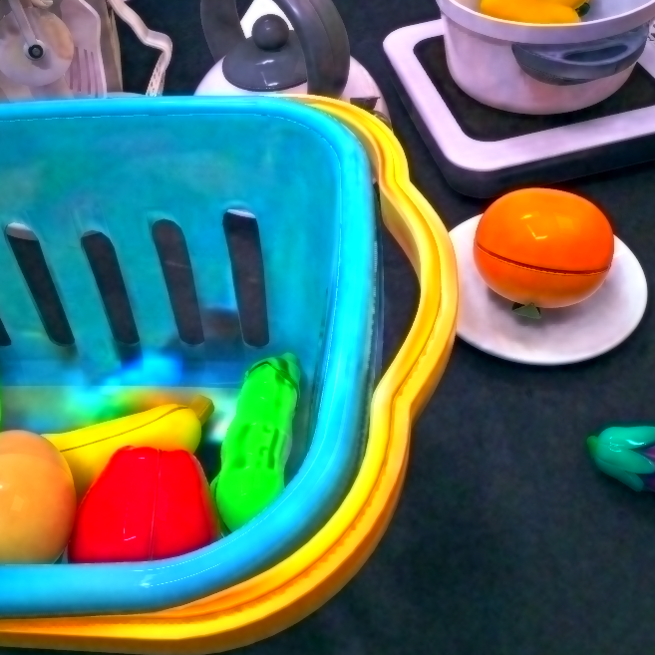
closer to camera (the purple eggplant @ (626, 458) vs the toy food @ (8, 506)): The toy food.
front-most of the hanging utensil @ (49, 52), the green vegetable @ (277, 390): The green vegetable.
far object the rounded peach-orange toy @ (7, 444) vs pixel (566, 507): Pixel (566, 507).
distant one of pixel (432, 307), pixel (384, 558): Pixel (384, 558).
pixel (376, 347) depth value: 197 mm.
